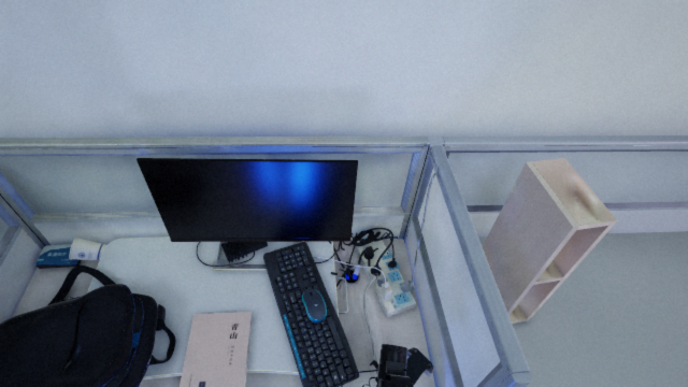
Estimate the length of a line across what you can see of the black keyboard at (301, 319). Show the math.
Actual size ≈ 15.1 cm
Edge pixels: (283, 325), (335, 309)
Apparent size = √((335 - 283)² + (325 - 309)²) = 54 px
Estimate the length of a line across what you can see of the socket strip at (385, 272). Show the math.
Actual size ≈ 26.3 cm
Edge pixels: (371, 241), (404, 311)
Apparent size = √((404 - 371)² + (311 - 241)²) = 77 px
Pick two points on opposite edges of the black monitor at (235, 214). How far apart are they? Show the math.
Actual size ≈ 54.6 cm
Edge pixels: (160, 214), (353, 215)
Apparent size = √((353 - 160)² + (215 - 214)²) = 193 px
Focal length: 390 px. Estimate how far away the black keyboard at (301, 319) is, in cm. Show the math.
Distance from the camera = focal length · actual size / apparent size = 390 · 15.1 / 54 = 109.1 cm
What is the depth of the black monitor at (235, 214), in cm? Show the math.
Distance from the camera = focal length · actual size / apparent size = 390 · 54.6 / 193 = 110.3 cm
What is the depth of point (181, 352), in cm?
105.5
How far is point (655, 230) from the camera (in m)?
1.498
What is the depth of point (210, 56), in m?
0.917
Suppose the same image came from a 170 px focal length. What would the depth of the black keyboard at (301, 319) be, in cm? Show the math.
Distance from the camera = focal length · actual size / apparent size = 170 · 15.1 / 54 = 47.5 cm
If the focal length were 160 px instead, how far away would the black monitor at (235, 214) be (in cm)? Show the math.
Distance from the camera = focal length · actual size / apparent size = 160 · 54.6 / 193 = 45.3 cm
